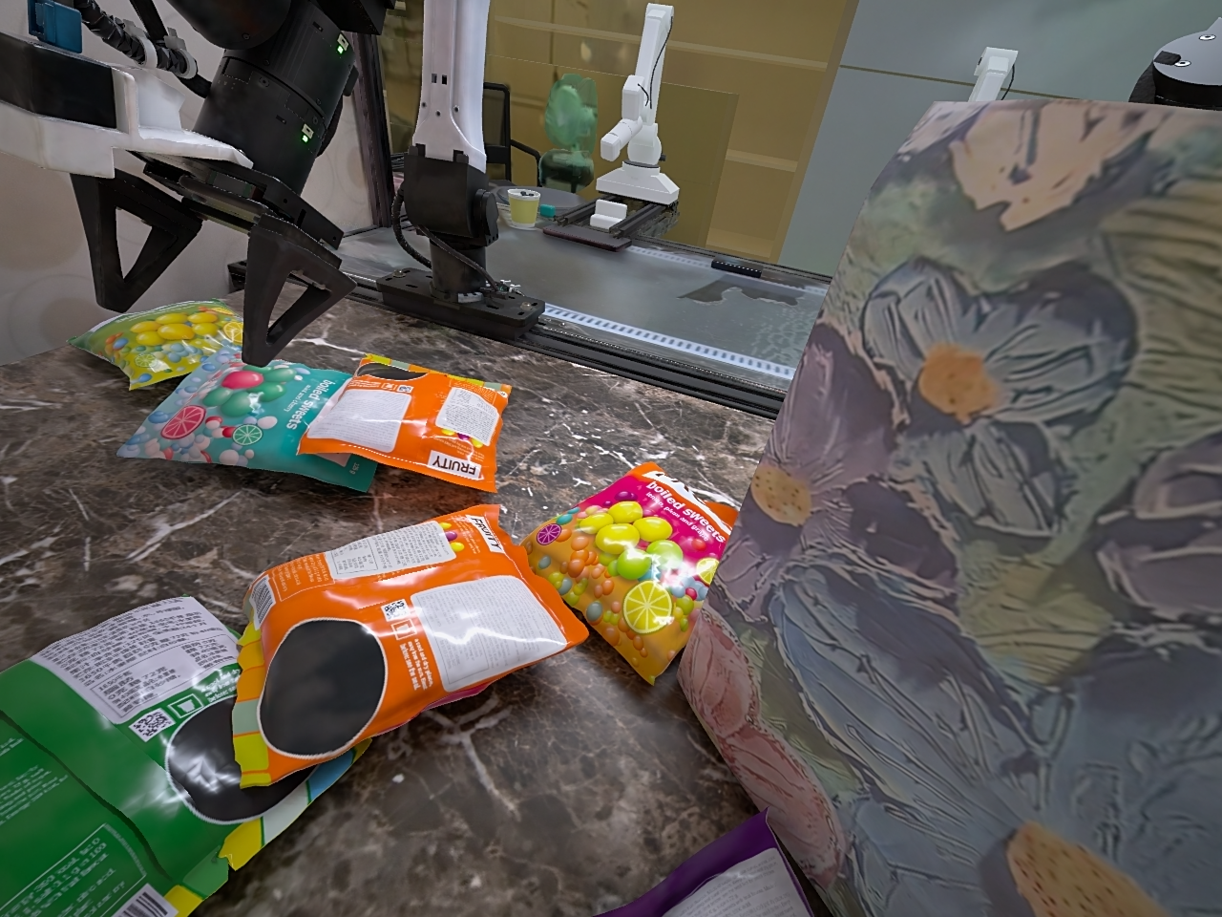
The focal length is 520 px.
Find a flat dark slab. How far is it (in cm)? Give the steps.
Pixel: (581, 237)
Edges: (548, 226), (628, 247)
Size in the image = sqrt((628 - 548)^2 + (247 - 226)^2) = 83 px
True size ≈ 16.0 cm
Depth = focal length * true size / size in the image = 520 * 16.0 / 83 = 100.2 cm
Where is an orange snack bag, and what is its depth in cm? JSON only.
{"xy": [385, 404], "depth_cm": 38.1}
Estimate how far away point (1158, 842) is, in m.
0.11
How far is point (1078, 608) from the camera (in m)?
0.11
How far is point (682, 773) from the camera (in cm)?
24.8
